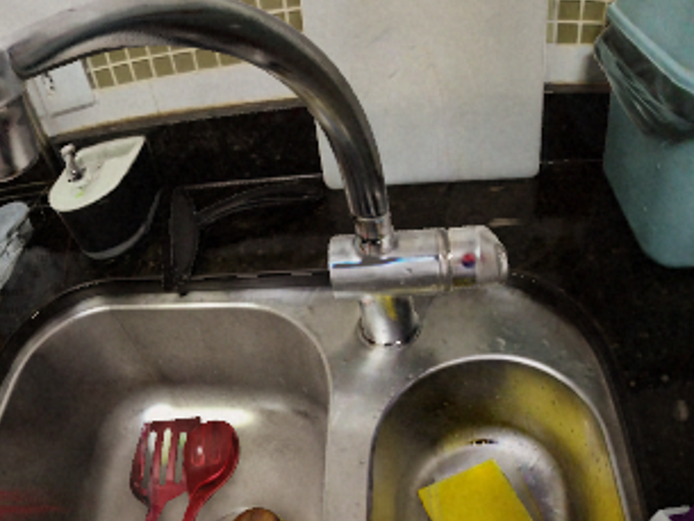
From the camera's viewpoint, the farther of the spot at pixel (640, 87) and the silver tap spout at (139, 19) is the spot at pixel (640, 87).
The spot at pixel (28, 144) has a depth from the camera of 6.3 in.
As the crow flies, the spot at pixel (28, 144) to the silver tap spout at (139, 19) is 2.5 in.
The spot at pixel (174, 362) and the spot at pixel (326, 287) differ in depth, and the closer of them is the spot at pixel (326, 287).
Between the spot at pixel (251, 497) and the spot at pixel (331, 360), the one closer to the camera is the spot at pixel (331, 360).
